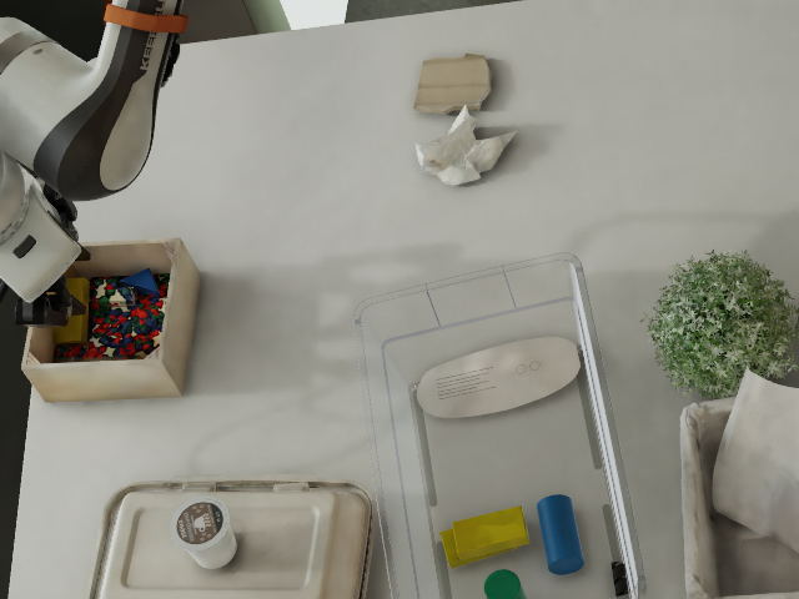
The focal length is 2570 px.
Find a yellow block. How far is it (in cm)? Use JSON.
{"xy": [496, 530], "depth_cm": 212.0}
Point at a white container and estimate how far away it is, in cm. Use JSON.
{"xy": [210, 540], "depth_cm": 206.9}
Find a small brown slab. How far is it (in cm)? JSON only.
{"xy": [441, 76], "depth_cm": 240.8}
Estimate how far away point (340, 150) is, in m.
2.40
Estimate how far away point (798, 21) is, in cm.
236.1
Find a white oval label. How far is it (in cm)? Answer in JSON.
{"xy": [522, 386], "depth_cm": 221.1}
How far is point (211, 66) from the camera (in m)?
2.49
